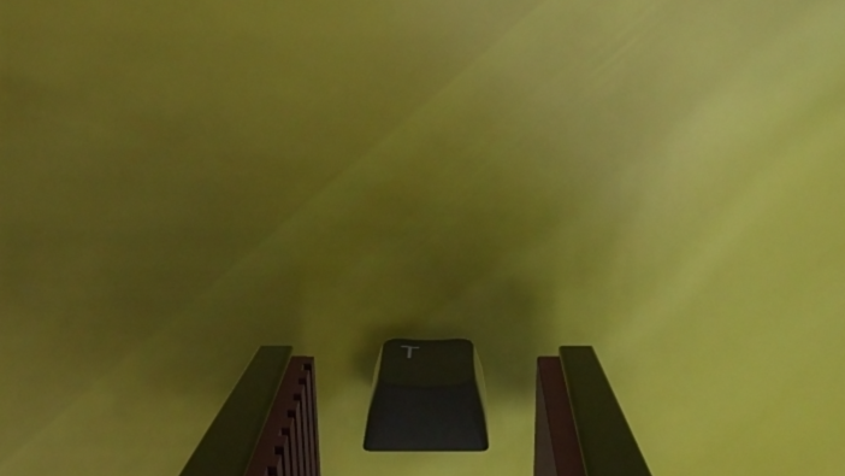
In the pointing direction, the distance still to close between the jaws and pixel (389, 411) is 0.6 centimetres.
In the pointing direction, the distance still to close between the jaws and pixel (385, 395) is 0.7 centimetres.
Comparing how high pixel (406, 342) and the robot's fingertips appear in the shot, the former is higher.
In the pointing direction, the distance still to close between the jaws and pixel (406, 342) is 2.0 centimetres.
